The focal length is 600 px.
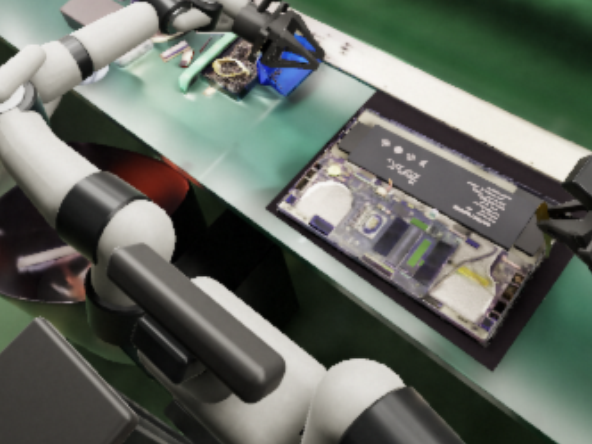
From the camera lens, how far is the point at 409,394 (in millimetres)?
488

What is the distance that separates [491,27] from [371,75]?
0.849 feet

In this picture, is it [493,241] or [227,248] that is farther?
[227,248]

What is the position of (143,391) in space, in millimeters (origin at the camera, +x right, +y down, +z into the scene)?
(-418, 453, 1660)

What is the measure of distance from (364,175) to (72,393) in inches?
25.75

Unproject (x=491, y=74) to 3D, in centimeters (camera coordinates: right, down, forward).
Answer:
(34.6, -26.7, 108.0)

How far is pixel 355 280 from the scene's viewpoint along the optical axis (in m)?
0.907

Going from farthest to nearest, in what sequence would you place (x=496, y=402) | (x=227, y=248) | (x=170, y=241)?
1. (x=227, y=248)
2. (x=496, y=402)
3. (x=170, y=241)

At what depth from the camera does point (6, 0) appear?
4.433ft

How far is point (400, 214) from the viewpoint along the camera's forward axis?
92.7 cm

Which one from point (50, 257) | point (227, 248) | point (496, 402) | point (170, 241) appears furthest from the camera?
point (50, 257)

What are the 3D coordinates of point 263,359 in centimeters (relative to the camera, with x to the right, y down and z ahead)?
(-2.6, 10.0, 45.8)

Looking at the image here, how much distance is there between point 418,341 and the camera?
2.807ft

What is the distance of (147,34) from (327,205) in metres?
0.379

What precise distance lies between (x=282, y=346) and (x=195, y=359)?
14.4 cm

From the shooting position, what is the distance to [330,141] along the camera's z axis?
1.029 metres

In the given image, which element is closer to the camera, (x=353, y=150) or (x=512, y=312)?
(x=512, y=312)

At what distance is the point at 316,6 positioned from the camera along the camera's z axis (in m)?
1.223

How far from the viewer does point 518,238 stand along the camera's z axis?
88.5cm

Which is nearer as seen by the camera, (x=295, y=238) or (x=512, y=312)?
(x=512, y=312)

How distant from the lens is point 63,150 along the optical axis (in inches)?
25.28

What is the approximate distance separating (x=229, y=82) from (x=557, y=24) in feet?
2.022

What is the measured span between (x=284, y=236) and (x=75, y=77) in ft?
1.300
